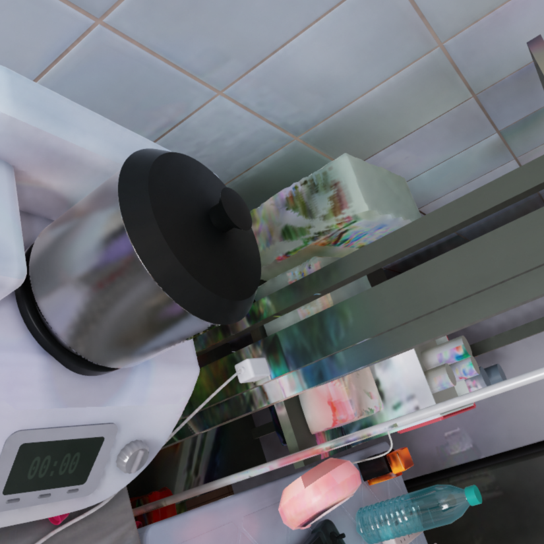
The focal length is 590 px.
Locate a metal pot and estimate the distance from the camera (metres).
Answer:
(73, 290), 0.472 metres

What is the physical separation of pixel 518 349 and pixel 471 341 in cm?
12.6

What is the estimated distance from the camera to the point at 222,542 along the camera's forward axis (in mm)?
791

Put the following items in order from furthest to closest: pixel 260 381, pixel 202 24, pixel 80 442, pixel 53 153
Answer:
pixel 260 381, pixel 202 24, pixel 80 442, pixel 53 153

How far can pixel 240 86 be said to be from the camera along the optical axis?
0.774m

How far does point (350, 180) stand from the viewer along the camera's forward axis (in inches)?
34.47

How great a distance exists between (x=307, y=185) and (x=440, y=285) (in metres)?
0.287

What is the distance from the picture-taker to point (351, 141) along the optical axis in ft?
3.328

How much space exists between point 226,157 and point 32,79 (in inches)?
13.45

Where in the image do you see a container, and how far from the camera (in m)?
(207,270), 0.461 m

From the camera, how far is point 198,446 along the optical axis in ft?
5.028

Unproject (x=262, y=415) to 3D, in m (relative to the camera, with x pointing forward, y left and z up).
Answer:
(1.963, 0.031, -0.484)

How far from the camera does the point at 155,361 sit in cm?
62.4

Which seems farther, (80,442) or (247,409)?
(247,409)

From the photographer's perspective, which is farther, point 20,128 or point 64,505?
point 64,505

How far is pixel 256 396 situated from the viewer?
86.7 cm

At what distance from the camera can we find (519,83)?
101.5cm

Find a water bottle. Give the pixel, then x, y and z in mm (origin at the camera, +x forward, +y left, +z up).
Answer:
[412,511], at (1018, -248, -423)

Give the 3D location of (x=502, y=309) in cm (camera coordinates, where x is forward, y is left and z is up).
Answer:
(69.7, -27.5, -4.5)

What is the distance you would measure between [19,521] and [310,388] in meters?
0.420
